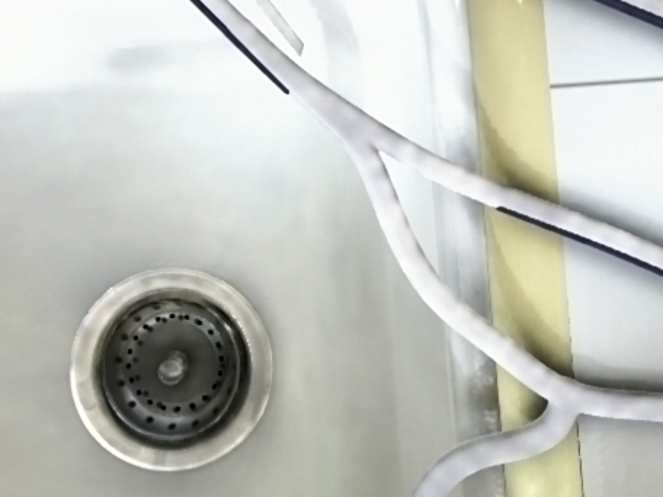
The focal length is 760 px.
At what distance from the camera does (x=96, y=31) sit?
38.7 cm

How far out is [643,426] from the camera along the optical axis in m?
0.27

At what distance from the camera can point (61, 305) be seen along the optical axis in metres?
0.43

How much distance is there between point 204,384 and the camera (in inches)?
18.20

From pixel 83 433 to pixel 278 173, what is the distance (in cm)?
18.3

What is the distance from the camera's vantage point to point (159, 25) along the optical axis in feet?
1.27

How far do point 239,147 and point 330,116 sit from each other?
18.9 cm

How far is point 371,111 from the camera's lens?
38.5 centimetres

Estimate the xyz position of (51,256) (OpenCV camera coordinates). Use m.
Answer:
(-0.159, 0.002, 0.424)

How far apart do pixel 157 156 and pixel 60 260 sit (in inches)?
3.17

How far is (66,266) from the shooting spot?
0.43 metres

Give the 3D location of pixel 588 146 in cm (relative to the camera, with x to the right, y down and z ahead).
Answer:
(8.6, -3.6, 25.7)

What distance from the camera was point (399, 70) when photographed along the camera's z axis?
323 millimetres

